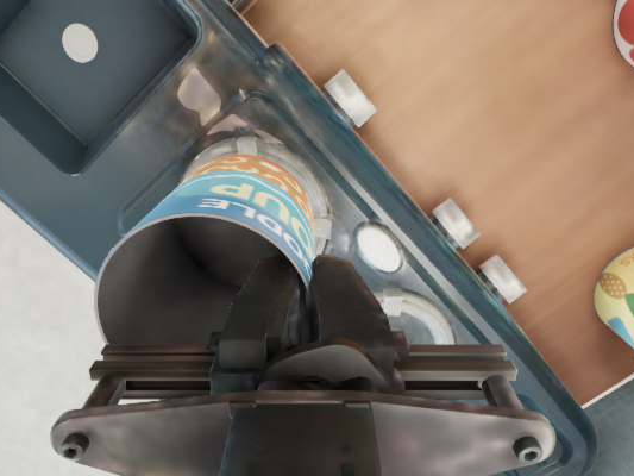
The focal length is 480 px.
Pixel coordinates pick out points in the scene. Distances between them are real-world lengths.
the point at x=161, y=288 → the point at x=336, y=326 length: 9.4 cm
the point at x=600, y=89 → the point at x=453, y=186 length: 9.2 cm
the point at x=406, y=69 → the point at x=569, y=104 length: 9.3 cm
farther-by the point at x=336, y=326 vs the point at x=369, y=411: 2.2 cm
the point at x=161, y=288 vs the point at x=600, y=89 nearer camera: the point at x=161, y=288
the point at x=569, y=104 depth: 26.4 cm
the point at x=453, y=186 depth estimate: 28.0 cm
